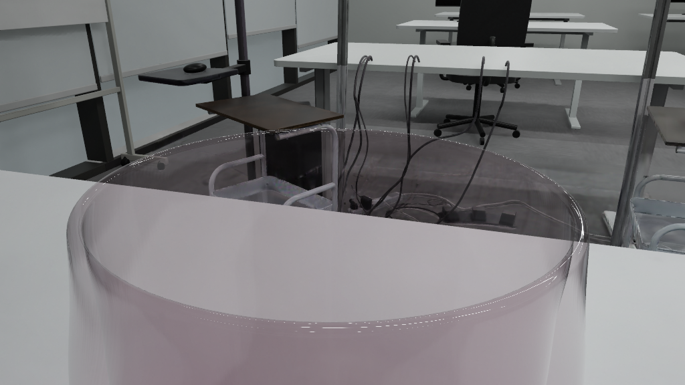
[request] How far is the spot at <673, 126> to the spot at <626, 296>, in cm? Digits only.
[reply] 115.9
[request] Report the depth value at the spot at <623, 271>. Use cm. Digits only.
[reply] 50.8
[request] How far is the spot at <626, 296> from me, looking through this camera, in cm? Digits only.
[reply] 46.7
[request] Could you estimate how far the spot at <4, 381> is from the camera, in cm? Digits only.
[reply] 36.7
